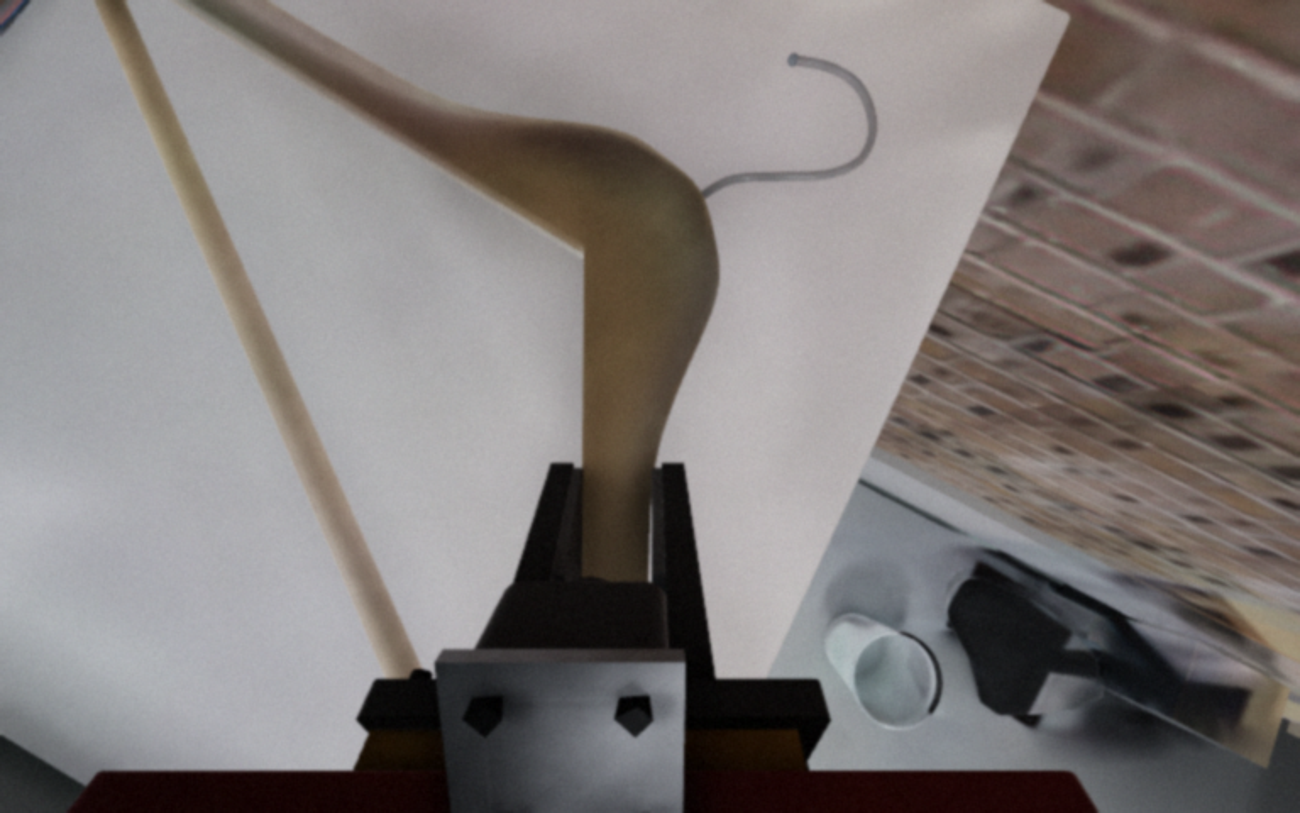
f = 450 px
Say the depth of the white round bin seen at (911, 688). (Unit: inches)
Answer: Depth: 56.0 in.
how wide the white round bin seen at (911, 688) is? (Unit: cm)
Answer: Something like 26.3 cm.
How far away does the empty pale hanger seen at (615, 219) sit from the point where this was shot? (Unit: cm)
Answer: Estimated at 14.6 cm.
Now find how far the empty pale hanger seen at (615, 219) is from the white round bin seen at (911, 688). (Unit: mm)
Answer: Best guess: 1800 mm.
